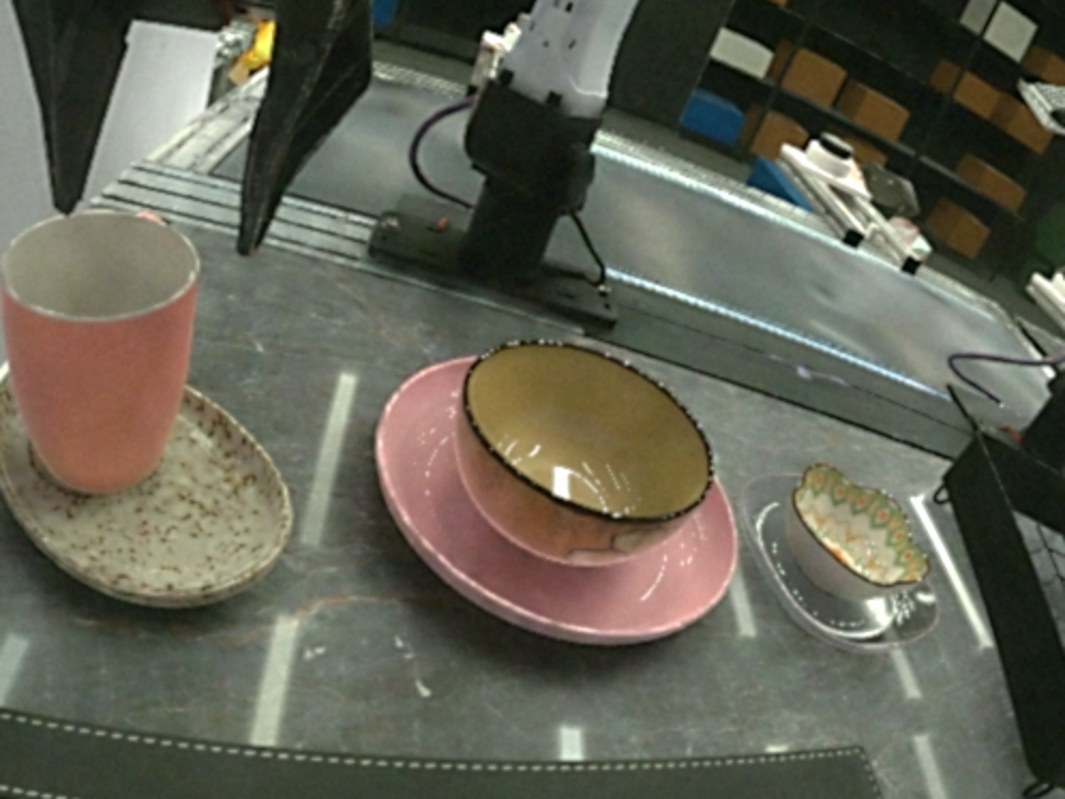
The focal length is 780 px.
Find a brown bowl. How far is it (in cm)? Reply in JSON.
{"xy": [596, 455], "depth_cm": 43.8}
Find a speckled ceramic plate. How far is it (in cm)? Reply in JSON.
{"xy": [146, 551], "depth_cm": 30.1}
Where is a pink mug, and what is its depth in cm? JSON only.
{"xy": [114, 303], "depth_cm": 32.2}
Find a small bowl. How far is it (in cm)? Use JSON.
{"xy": [875, 551], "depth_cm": 46.1}
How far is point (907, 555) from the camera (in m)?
0.44
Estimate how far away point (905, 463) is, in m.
0.61
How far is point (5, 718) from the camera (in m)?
0.17
